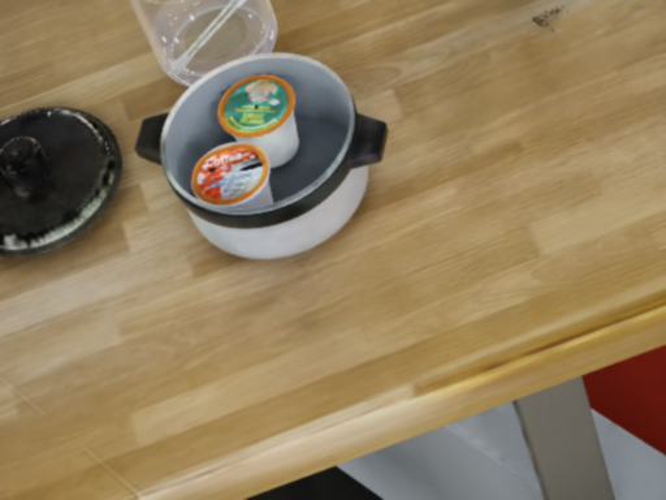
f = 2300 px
Please determine how far apart the point at (333, 111) and the coffee pod seen at (250, 112) are. Answer in m. Reply in plain English.
Answer: The distance separating the point at (333, 111) and the coffee pod seen at (250, 112) is roughly 0.06 m.
what depth is the coffee pod seen at (250, 112) at
Answer in m. Reply in plain English.
Answer: Relative to the camera, the coffee pod seen at (250, 112) sits at a depth of 1.47 m.
What's the distance between the point at (51, 39) and the point at (108, 190)? Answer in m. Reply in plain English.
Answer: As the crow flies, the point at (51, 39) to the point at (108, 190) is 0.16 m.
How far are the point at (232, 324) and the point at (574, 107) from each other? Answer in m. Reply in plain English.
Answer: distance from the point at (232, 324) to the point at (574, 107) is roughly 0.26 m
Say the depth of the point at (623, 24). Answer in m. Reply in plain English.
Answer: The point at (623, 24) is at a depth of 1.50 m.
Where along the depth axis is the point at (108, 190), counting from the camera? Answer in m. Reply in plain English.
Answer: From where the picture was taken, the point at (108, 190) is about 1.50 m away.
Checking: how far is the point at (333, 111) from my camera right now? Answer in m. Reply in plain English.
Answer: Relative to the camera, the point at (333, 111) sits at a depth of 1.49 m.
